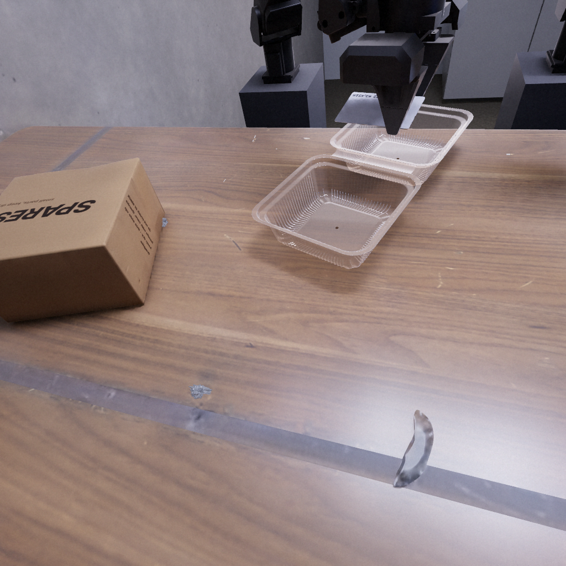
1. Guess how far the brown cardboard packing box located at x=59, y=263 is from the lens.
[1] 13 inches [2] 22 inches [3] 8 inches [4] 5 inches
1
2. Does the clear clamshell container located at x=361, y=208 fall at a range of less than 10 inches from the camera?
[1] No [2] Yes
1
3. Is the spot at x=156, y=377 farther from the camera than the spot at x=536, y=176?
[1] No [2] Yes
1
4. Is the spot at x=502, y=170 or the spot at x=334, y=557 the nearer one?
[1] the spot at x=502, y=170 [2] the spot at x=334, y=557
2
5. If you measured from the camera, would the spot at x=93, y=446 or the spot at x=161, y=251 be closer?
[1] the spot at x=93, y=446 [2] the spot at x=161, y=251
1
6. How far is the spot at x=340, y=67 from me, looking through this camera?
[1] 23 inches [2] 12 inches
2
